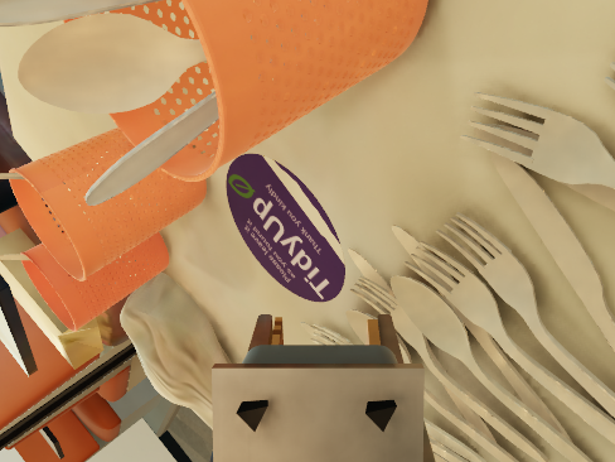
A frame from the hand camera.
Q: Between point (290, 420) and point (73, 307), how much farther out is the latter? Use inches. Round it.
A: Approx. 18 inches.
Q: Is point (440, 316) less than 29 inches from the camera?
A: Yes.
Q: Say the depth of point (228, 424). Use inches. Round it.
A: Approx. 3 inches.
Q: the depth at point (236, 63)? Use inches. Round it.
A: Approx. 6 inches.
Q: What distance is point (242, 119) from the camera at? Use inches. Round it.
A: Approx. 7 inches.
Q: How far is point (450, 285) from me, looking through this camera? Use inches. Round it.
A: Approx. 12 inches.
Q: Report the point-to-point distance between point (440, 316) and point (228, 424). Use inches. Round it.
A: Approx. 10 inches.
